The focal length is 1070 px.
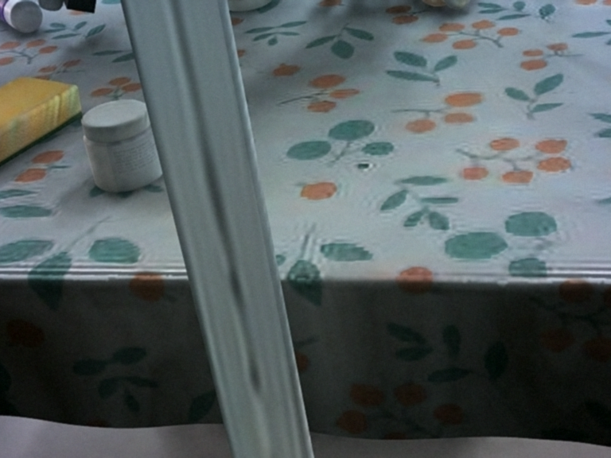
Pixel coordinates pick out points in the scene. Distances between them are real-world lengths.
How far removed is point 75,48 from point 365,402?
528 millimetres

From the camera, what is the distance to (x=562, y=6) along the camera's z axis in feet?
3.081

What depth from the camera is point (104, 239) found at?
0.693 meters

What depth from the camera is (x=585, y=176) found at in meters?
0.674

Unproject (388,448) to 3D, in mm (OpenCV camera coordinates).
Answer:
(114, 300, 1465)

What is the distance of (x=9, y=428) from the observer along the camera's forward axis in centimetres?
162.4

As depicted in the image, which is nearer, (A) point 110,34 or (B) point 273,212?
(B) point 273,212

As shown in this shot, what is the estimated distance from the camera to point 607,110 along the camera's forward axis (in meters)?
0.751

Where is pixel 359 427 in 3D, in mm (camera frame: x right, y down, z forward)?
(34, 125, 675)

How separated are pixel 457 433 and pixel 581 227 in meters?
0.151

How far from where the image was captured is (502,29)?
912 mm

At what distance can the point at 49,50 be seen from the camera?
3.385 feet

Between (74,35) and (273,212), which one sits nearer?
(273,212)

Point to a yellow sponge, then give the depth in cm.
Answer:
(22,120), 81.7 cm

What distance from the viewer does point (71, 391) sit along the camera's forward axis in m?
0.715

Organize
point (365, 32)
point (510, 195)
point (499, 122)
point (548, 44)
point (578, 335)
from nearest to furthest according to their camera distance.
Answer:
1. point (578, 335)
2. point (510, 195)
3. point (499, 122)
4. point (548, 44)
5. point (365, 32)

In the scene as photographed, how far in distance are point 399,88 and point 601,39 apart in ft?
0.571

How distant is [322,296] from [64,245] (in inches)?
7.23
